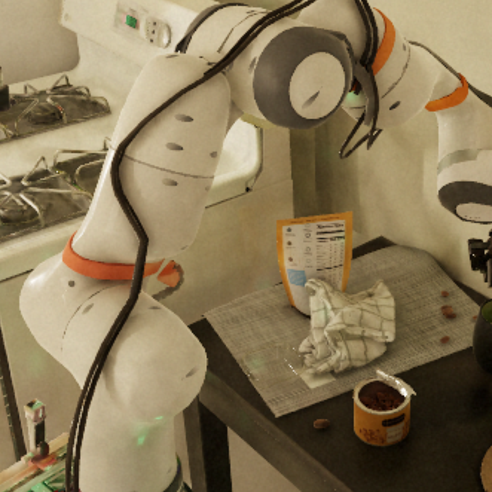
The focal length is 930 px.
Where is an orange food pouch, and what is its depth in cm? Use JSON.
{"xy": [302, 254], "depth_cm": 160.8}
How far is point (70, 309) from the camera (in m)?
0.945
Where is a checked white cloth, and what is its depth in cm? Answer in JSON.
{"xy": [345, 318], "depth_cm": 153.9}
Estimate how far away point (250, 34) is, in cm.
94.2
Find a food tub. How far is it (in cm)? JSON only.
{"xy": [369, 431], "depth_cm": 135.8}
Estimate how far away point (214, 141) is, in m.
0.933
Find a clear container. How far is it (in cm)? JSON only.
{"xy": [284, 360], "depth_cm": 153.1}
